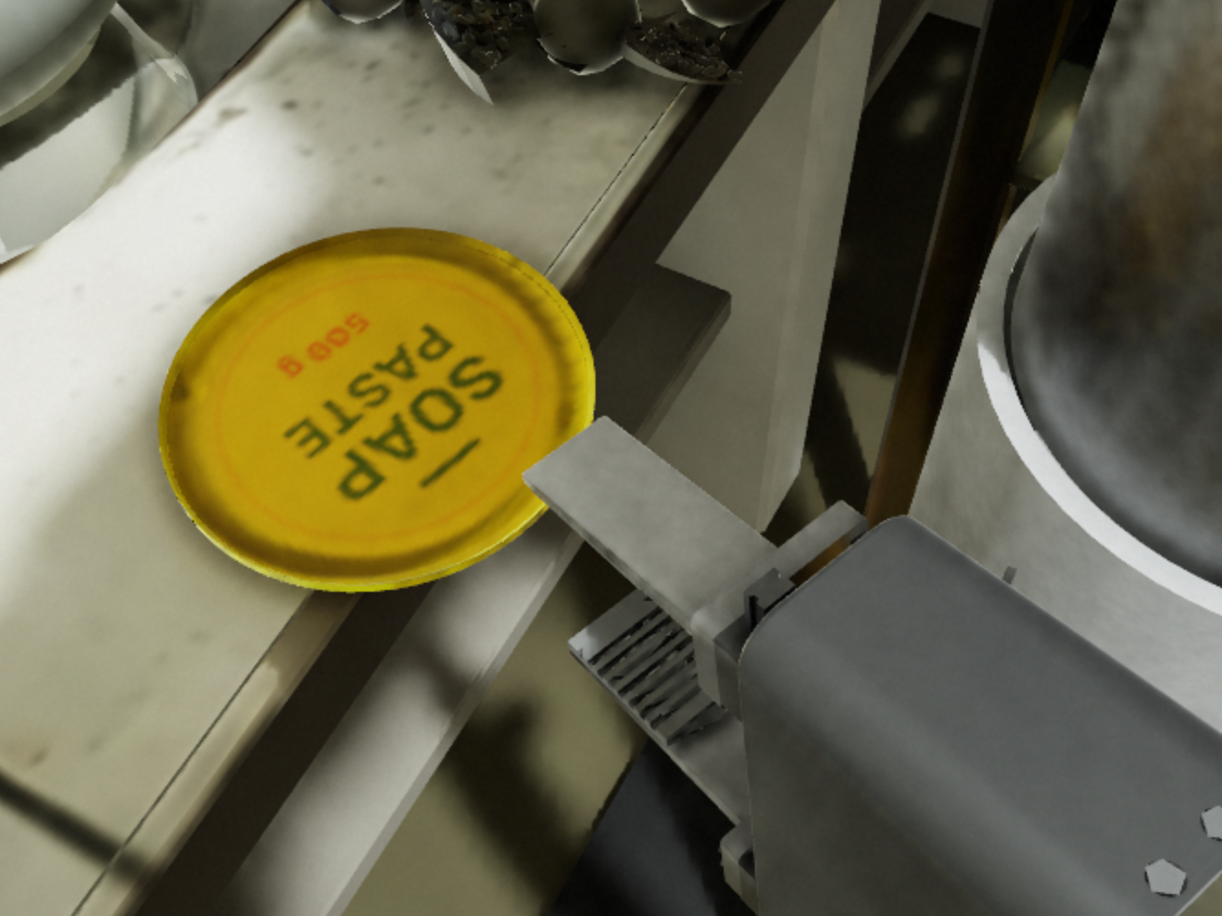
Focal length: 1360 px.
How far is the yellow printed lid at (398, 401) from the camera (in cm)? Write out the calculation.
Real span ~ 12.7 cm
Opposite edges: (168, 479), (587, 339)
Span in pixels = sqrt((587 - 168)**2 + (479 - 339)**2) = 442 px
Distance = focal length * real span / span in pixels = 1360 * 12.7 / 442 = 39.1 cm
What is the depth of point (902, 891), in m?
0.223
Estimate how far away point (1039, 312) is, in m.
0.345
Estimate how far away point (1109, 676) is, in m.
0.205
